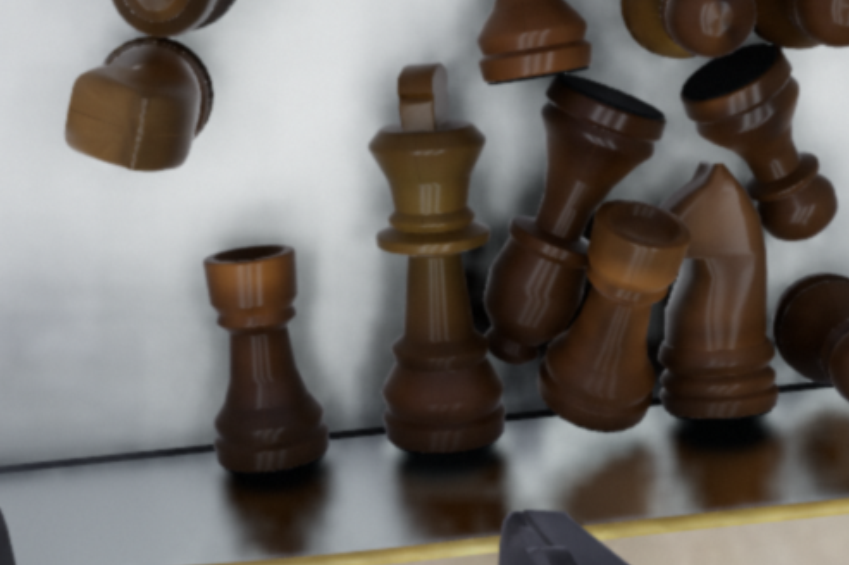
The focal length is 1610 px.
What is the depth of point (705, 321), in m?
0.229
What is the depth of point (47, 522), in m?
0.222
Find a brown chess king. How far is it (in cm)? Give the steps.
Position in the image: (457, 412)
Edges: (420, 62), (447, 454)
Size in the image = sqrt((447 - 420)^2 + (454 - 62)^2) = 393 px
Actual size ≈ 5.6 cm
Depth = focal length * actual size / size in the image = 1610 * 5.6 / 393 = 22.9 cm
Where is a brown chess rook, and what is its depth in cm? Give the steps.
Position in the image: (603, 397)
Edges: (581, 426), (654, 205)
Size in the image = sqrt((654 - 581)^2 + (426 - 205)^2) = 233 px
Actual size ≈ 3.3 cm
Depth = focal length * actual size / size in the image = 1610 * 3.3 / 233 = 22.8 cm
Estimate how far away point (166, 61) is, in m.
0.218
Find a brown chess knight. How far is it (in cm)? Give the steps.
Position in the image: (727, 343)
Edges: (709, 163), (720, 420)
Size in the image = sqrt((720 - 709)^2 + (420 - 163)^2) = 257 px
Actual size ≈ 3.6 cm
Depth = focal length * actual size / size in the image = 1610 * 3.6 / 257 = 22.6 cm
